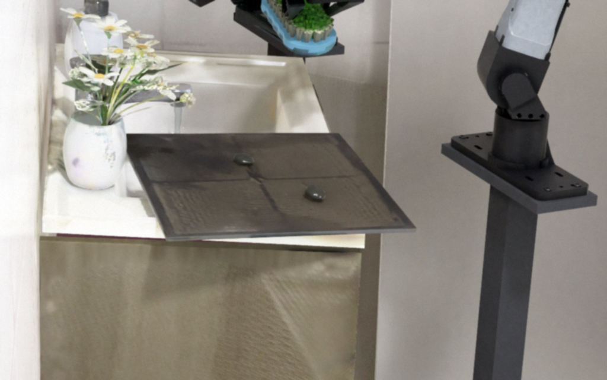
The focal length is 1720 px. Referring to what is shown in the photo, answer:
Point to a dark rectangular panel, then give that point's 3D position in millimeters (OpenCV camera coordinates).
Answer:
[256,203], at (-51, 15, 1871)

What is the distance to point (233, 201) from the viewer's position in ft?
6.14

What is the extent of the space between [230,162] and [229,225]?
17.5 cm

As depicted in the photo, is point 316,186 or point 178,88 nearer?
point 316,186

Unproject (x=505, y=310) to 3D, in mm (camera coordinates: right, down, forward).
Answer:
(239, 143, 2038)

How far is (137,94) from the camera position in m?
2.05

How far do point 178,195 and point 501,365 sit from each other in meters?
0.47

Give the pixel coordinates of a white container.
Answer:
(96,150)

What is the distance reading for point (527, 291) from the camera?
6.702 feet

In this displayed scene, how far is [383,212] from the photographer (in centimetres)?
188.4

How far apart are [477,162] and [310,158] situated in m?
0.20

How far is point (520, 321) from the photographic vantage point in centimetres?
205.4

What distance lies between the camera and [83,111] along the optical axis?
192.1cm

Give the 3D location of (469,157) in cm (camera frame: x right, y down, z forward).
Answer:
(19.5, -3.9, 202.7)

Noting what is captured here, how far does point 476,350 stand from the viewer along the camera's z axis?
209.1cm

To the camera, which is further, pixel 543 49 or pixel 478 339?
pixel 478 339

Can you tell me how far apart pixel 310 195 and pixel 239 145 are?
175 mm

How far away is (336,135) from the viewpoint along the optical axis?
6.879ft

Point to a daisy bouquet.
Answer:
(100,66)

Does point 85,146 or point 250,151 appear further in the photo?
point 250,151
